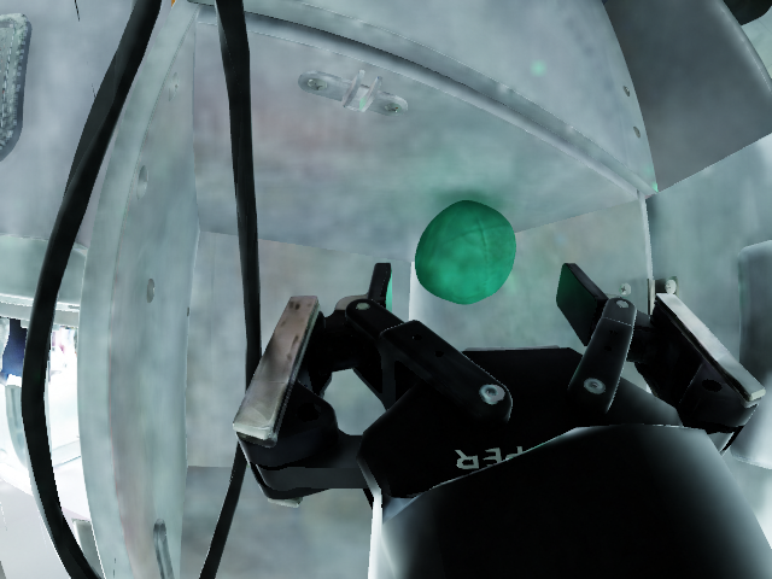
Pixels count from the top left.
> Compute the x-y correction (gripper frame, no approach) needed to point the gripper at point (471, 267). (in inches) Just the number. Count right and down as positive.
0.1, 0.4
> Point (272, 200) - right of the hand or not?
No
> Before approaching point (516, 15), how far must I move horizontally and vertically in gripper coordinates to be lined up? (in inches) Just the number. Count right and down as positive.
0.7, -4.9
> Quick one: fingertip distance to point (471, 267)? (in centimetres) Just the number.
3.0
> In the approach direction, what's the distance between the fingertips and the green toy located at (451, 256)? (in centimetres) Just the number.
2.9
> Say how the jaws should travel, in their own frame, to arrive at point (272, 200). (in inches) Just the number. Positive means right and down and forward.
-5.0, -0.6, 3.1
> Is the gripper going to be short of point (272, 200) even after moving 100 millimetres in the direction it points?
No
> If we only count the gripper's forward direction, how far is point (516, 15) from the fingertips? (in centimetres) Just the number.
1.7
